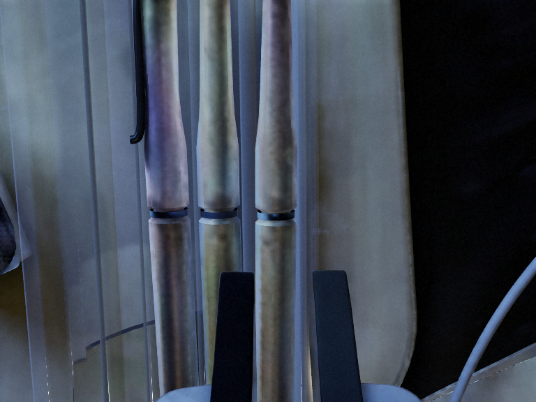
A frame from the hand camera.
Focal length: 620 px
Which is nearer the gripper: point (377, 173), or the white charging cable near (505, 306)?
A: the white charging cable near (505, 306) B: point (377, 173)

B

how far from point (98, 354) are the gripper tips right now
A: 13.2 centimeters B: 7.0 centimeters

B

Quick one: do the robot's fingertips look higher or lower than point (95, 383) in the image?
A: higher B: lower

A

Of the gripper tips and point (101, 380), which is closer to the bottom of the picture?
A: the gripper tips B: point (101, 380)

B

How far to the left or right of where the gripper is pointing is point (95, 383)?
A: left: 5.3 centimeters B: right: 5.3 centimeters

A

